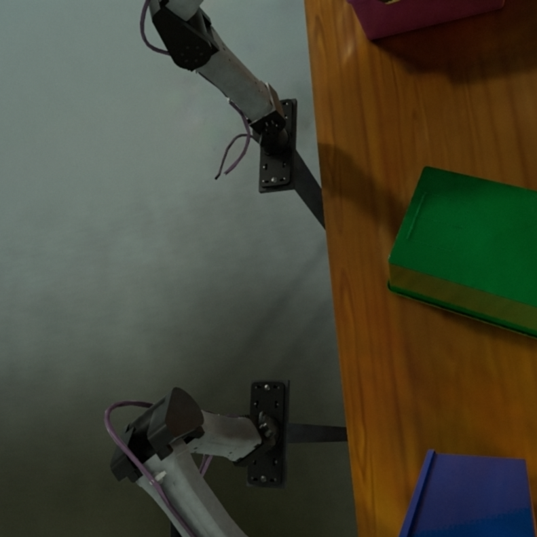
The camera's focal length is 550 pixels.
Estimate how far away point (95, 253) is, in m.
2.447
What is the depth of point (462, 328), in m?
1.017
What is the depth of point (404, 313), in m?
1.055
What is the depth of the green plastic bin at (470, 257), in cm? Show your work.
Physical span ≈ 24.7 cm
Edges: (471, 319), (514, 185)
Apparent span = √((514 - 471)² + (319 - 185)²) = 141 px
Distance = focal length × physical span / apparent span = 550 × 24.7 / 141 = 96.3 cm
